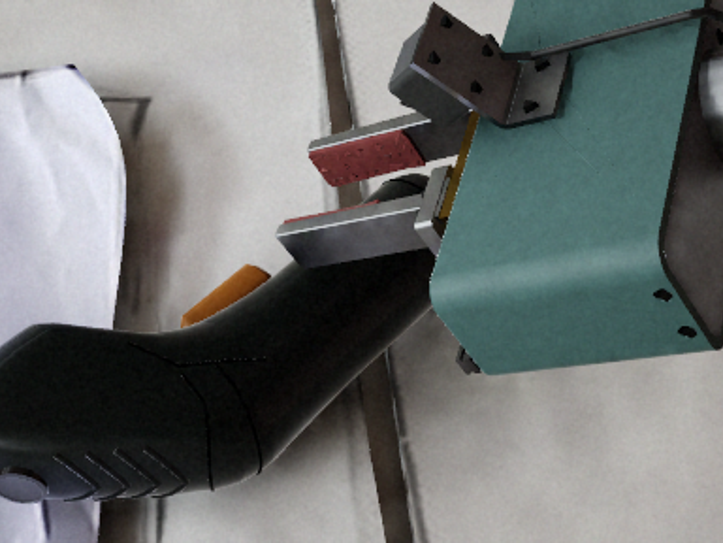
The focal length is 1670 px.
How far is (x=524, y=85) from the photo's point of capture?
511 mm

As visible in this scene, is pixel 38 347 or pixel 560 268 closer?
pixel 560 268

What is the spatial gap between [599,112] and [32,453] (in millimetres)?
215

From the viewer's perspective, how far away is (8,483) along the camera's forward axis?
21.84 inches

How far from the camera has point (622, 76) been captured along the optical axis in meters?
0.492

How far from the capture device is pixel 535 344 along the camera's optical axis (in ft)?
1.568

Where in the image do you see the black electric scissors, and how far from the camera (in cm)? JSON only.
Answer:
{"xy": [25, 427], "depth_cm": 54.9}

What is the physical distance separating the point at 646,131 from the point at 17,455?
0.231 meters

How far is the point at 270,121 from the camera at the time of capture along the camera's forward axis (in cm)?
69.3

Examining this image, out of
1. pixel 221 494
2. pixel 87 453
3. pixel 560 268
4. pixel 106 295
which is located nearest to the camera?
pixel 560 268

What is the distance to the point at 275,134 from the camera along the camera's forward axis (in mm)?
689

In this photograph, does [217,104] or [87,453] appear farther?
[217,104]

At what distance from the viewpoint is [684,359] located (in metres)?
0.635

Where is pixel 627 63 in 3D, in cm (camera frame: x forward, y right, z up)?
(49.5, 7.9, 6.2)

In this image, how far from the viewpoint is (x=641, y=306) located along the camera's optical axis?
0.451 meters

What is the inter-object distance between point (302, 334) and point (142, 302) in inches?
3.58

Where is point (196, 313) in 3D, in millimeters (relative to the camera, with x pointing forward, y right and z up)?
(593, -58, -15)

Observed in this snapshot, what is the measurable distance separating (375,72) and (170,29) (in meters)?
0.091
